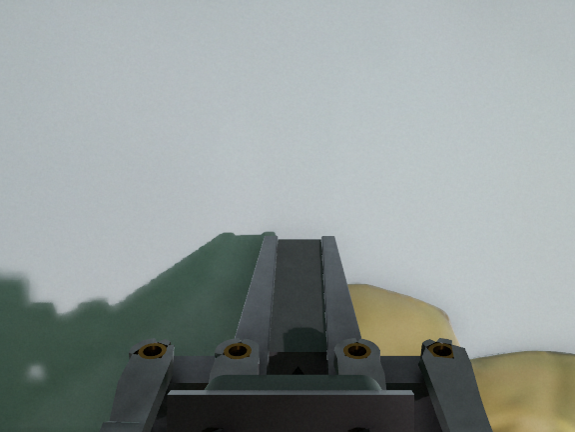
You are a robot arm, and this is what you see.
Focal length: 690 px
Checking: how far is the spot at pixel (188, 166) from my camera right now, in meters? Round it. 0.24 meters
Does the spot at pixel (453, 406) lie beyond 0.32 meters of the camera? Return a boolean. false
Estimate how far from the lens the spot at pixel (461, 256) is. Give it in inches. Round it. 10 inches
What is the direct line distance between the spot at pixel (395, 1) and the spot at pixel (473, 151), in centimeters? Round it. 7 centimeters
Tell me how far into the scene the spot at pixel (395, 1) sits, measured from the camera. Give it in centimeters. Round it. 29 centimeters
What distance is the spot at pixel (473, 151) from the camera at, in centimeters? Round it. 28 centimeters
